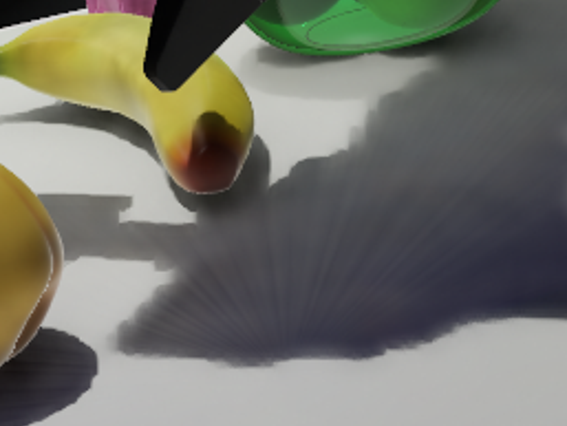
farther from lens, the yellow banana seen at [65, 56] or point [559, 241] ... the yellow banana seen at [65, 56]
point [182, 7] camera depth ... 0.380 metres
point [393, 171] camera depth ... 0.478 metres
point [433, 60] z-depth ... 0.582 metres
